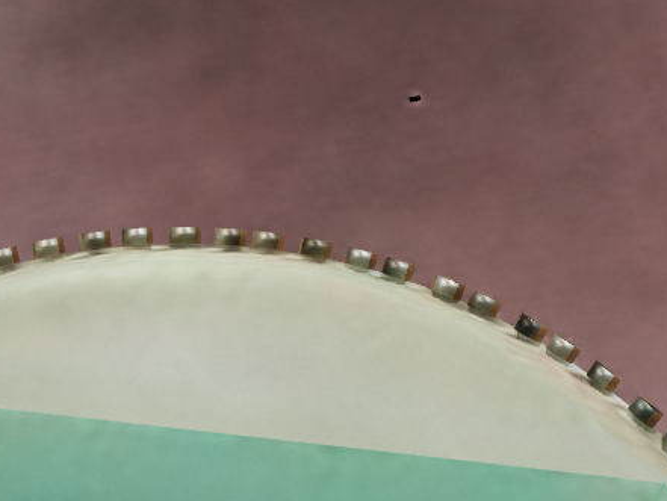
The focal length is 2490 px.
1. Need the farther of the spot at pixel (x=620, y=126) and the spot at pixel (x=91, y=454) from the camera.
The spot at pixel (x=620, y=126).
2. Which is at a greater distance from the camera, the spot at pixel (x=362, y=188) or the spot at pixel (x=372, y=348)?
The spot at pixel (x=362, y=188).
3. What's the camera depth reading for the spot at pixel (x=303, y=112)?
Approx. 22.7 in.
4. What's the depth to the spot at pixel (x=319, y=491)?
Approx. 15.2 in.
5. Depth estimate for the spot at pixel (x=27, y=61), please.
Approx. 23.0 in.
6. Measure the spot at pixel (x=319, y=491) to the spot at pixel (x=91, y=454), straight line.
Approx. 1.4 in.
